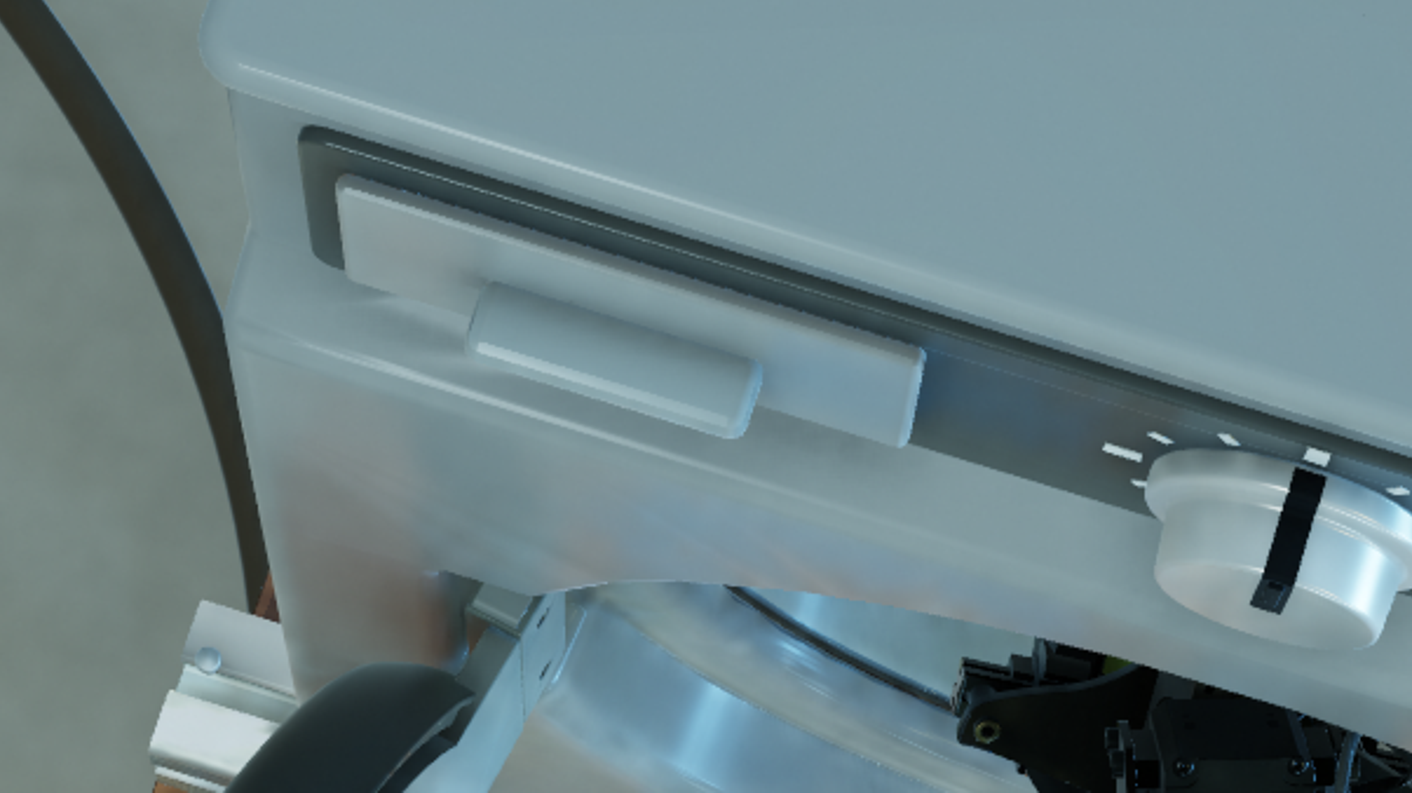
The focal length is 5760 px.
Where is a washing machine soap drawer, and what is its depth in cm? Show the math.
Pixel: (700, 336)
Endpoints: (342, 246), (912, 419)
Size in pixels = sqrt((912 - 342)^2 + (419 - 246)^2) = 596 px
Real size ≈ 10.1 cm
Distance from the camera = focal length * real size / size in pixels = 5760 * 10.1 / 596 = 97.6 cm
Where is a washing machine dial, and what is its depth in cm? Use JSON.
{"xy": [1234, 547], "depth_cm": 94.9}
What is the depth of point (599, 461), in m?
1.02
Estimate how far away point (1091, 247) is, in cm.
92.6
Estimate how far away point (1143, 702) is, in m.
1.18
